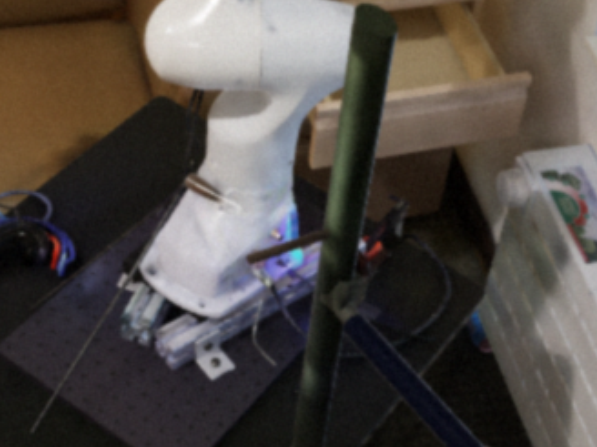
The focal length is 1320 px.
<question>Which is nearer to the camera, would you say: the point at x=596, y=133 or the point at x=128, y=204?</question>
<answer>The point at x=128, y=204.</answer>
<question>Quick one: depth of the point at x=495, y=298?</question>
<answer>Approx. 2.42 m.</answer>
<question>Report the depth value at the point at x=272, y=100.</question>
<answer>Approx. 1.54 m.</answer>
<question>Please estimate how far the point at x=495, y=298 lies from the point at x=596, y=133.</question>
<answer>Approx. 0.39 m.</answer>
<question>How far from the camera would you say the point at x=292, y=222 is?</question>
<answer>Approx. 1.70 m.</answer>
